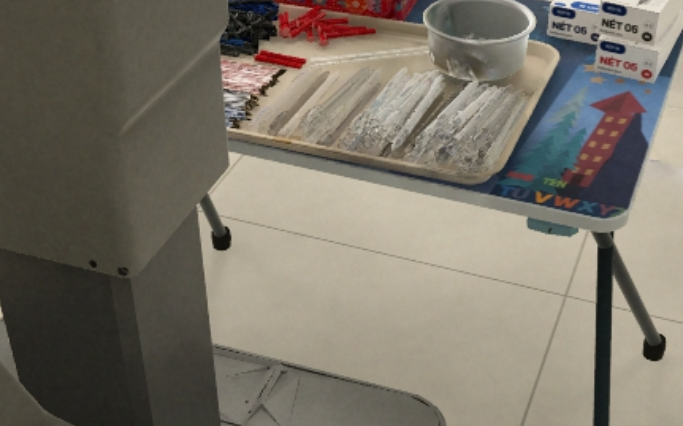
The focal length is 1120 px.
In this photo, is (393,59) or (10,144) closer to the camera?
(10,144)

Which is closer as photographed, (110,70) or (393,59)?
(110,70)

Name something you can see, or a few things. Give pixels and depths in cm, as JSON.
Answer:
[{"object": "gray cup", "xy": [501, 57], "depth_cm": 110.8}, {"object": "beige plastic tray", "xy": [544, 54], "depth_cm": 118.8}, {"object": "clear pen barrel", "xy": [471, 148], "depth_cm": 100.5}]

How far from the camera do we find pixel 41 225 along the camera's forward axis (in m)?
0.764

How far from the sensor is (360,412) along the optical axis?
1.087 metres

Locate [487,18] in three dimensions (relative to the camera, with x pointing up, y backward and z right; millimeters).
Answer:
(208, -1187, 156)

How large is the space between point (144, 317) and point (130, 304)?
25 mm

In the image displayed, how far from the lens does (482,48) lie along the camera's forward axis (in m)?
1.097

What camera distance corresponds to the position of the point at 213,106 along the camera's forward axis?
82.4 cm

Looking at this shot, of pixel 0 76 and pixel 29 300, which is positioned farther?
pixel 29 300

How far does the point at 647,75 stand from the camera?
1.149 m

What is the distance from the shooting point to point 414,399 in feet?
3.603

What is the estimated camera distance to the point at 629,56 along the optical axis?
3.764ft

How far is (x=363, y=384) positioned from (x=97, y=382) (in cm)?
32.8

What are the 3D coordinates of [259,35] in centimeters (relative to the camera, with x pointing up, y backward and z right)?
(19.5, -122.9, -9.0)

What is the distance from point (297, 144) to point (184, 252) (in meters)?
0.200

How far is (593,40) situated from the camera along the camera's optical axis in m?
1.222

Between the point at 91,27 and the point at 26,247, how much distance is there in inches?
7.84
